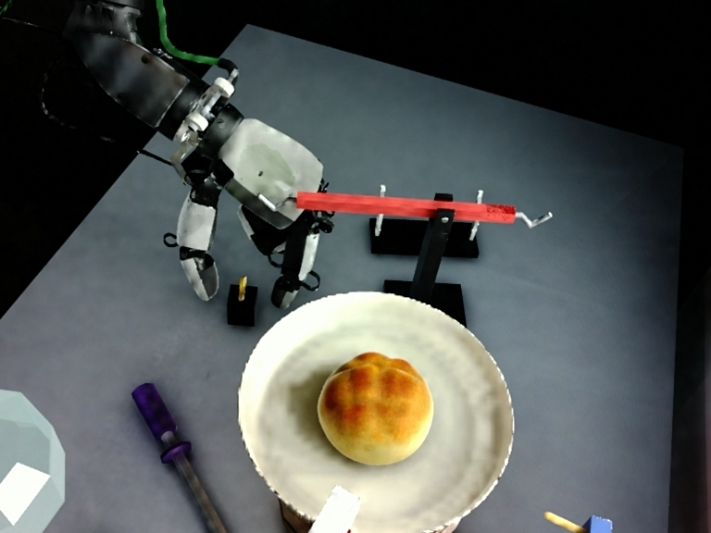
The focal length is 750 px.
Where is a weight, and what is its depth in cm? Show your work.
Location: (242, 314)
Edges: (227, 301), (257, 301)
Span in pixels = 257 - 227 = 30 px
True span: about 2.6 cm
Depth = focal length * true span / span in pixels = 750 * 2.6 / 30 = 65.0 cm
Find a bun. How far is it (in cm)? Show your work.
Location: (358, 400)
Edges: (320, 394), (430, 423)
Span in pixels = sqrt((430 - 320)^2 + (423 - 394)^2) = 114 px
True span: about 7.9 cm
Depth = focal length * true span / span in pixels = 750 * 7.9 / 114 = 52.0 cm
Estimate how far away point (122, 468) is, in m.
0.59
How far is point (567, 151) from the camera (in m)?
0.92
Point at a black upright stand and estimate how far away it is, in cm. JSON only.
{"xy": [432, 254], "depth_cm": 62.4}
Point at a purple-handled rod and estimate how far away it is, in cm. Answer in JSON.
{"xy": [166, 423], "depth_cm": 59.2}
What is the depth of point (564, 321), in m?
0.74
